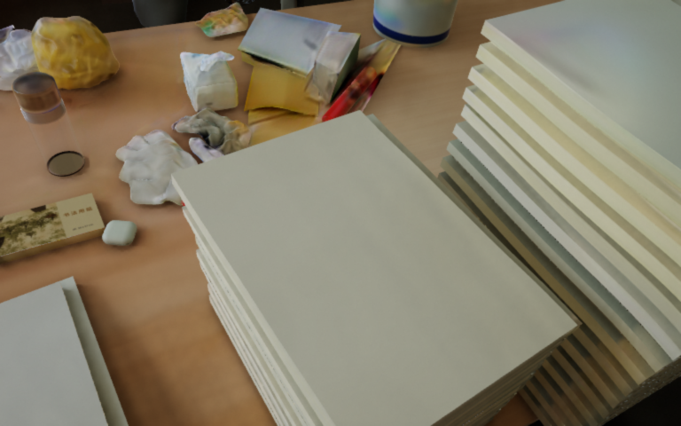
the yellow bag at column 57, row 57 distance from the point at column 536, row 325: 109.5 centimetres
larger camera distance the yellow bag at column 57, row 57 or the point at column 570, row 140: the yellow bag at column 57, row 57
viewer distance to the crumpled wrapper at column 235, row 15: 139.1 centimetres
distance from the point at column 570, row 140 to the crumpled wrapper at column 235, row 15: 107.1 centimetres
